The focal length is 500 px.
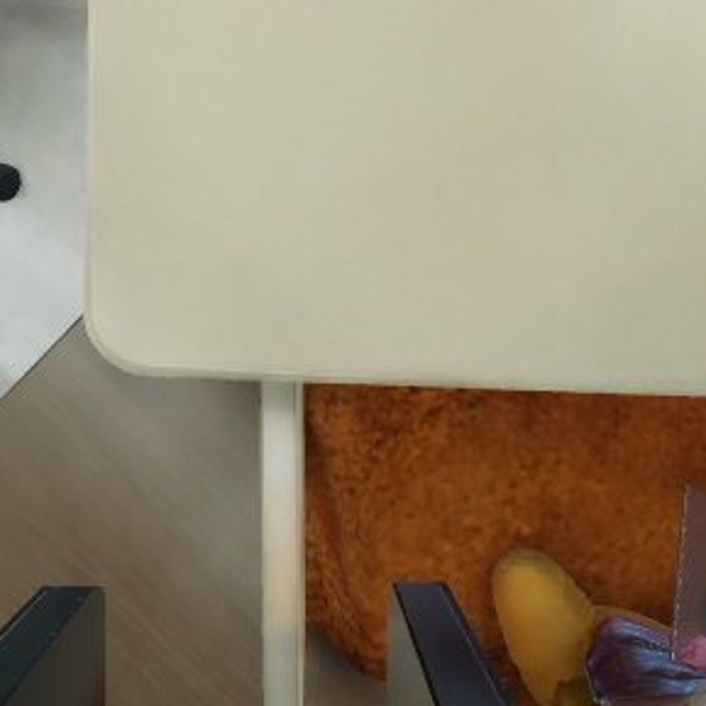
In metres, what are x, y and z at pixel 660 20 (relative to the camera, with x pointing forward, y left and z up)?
(0.054, -0.031, 0.035)

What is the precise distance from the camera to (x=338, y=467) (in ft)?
0.391

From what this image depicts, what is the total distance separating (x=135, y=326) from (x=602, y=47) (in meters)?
0.057

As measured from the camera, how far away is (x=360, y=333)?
0.176ft

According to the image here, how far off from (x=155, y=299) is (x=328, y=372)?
20mm

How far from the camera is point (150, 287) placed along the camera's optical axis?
0.051m

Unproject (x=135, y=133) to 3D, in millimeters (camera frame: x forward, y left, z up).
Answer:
(49, 24, 24)

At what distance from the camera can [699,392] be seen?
0.059 metres

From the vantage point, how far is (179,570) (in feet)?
0.541

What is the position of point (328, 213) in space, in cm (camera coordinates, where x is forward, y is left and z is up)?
(5.2, 0.4, 1.5)

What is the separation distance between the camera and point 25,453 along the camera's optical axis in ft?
0.509

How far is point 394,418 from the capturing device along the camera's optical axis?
0.112 metres

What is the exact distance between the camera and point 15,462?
15.5 cm

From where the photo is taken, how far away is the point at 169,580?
165mm
